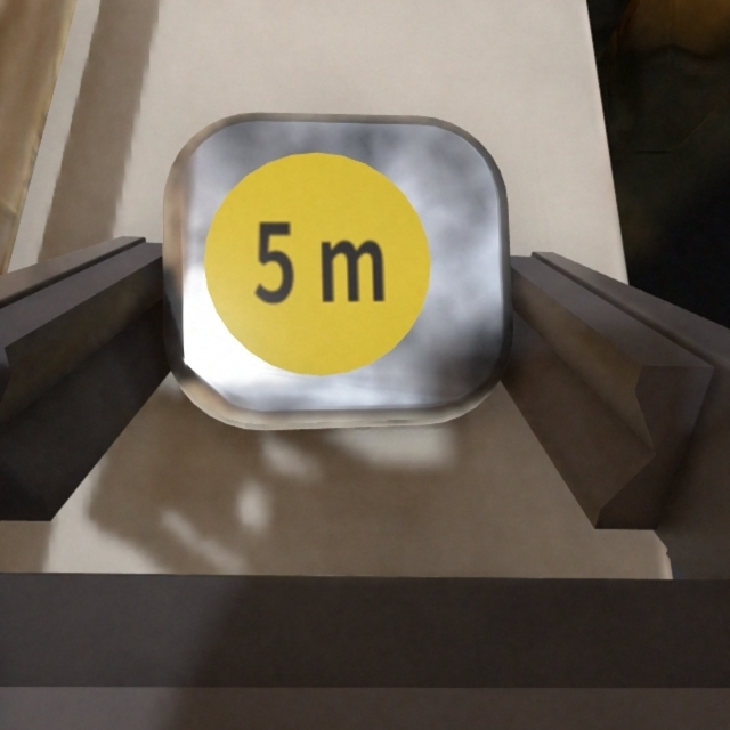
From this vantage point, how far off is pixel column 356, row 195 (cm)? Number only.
8.5
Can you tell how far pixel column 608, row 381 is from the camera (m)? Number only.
0.059
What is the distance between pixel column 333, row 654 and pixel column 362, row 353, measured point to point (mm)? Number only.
66
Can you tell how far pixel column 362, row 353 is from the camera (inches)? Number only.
3.3
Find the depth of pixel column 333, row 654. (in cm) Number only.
1.9
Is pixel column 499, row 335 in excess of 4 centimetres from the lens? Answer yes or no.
Yes
